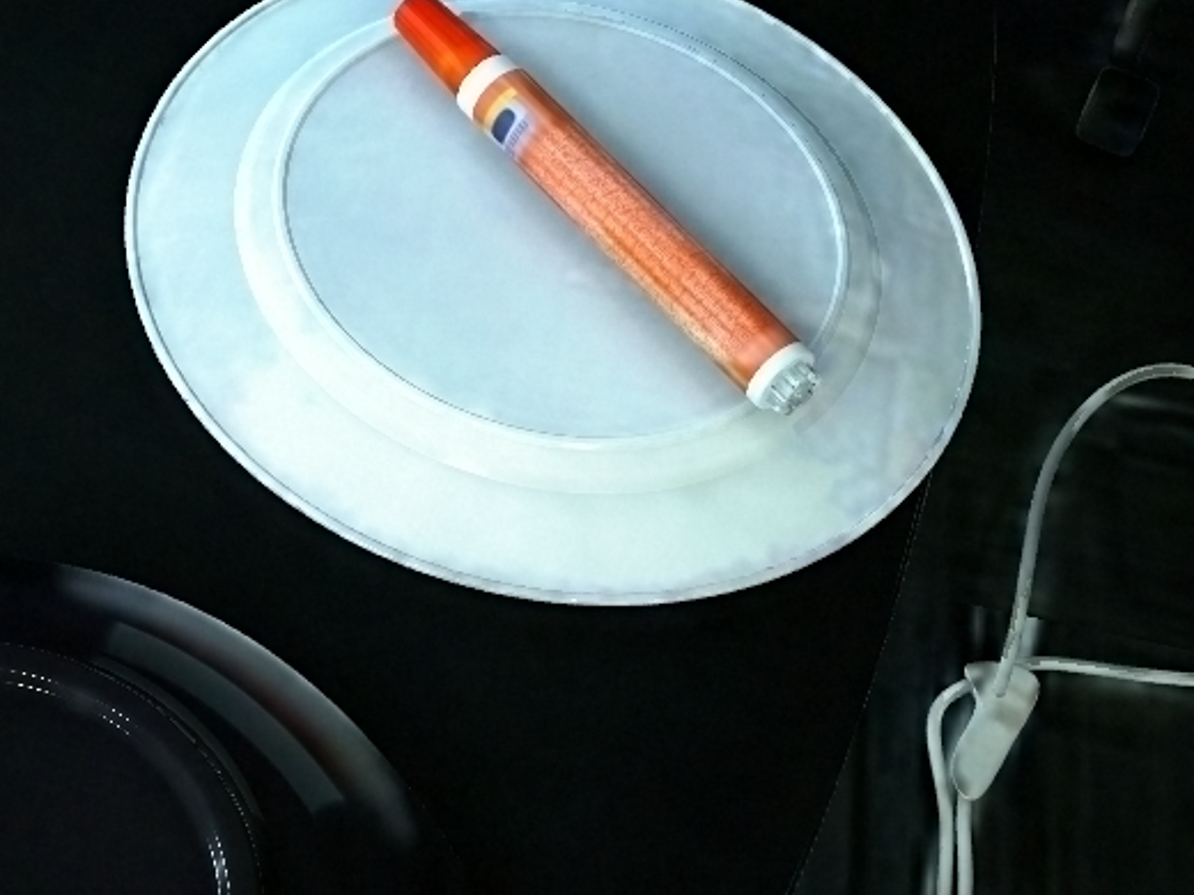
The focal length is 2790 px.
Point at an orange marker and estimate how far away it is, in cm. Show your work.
Location: (570, 150)
Edge pixels: (474, 69), (806, 401)
Size in the image = √((806 − 474)² + (401 − 69)²) = 470 px
True size ≈ 10.5 cm
Depth = focal length × true size ÷ size in the image = 2790 × 10.5 ÷ 470 = 62.3 cm
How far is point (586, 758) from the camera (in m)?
0.538
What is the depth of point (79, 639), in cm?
48.0
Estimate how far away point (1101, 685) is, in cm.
142.6
